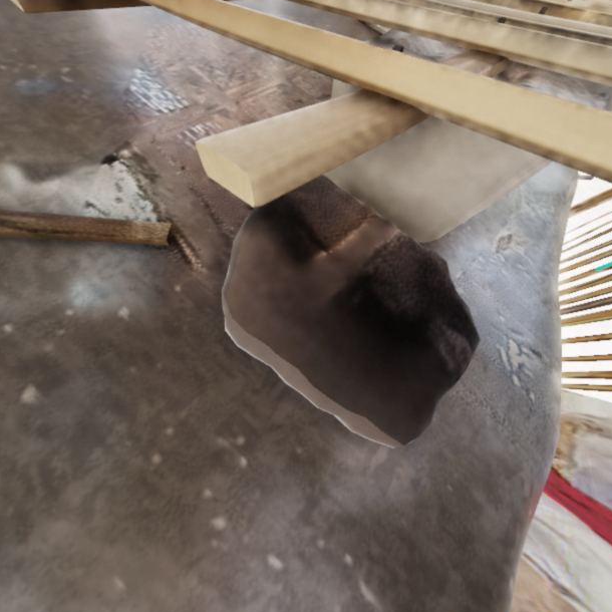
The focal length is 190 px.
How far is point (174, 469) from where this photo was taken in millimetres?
88

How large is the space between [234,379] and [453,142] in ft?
0.542

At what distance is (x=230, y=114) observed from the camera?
0.177 meters

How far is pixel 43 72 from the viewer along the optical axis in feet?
0.491

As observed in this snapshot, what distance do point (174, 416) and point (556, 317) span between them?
31.3 centimetres

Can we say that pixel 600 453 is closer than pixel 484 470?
No

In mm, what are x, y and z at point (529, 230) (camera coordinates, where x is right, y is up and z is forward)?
(245, 83, 216)

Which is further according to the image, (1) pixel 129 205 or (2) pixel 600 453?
(2) pixel 600 453

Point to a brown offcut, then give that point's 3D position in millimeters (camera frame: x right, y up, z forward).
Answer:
[29,227], at (-155, 44, 105)

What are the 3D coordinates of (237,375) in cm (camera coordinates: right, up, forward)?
(-3.9, -3.9, 10.7)

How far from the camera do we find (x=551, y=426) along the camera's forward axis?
0.470 ft

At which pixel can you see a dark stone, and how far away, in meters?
(331, 309), 0.076 meters

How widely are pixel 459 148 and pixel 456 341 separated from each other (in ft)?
0.311

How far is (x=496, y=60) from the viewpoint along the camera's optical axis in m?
0.076

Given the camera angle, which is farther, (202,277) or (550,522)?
(550,522)

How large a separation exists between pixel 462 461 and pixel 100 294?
0.764 ft

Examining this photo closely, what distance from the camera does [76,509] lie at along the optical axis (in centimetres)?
7.8

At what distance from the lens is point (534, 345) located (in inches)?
6.41

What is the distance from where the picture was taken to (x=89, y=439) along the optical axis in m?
0.085
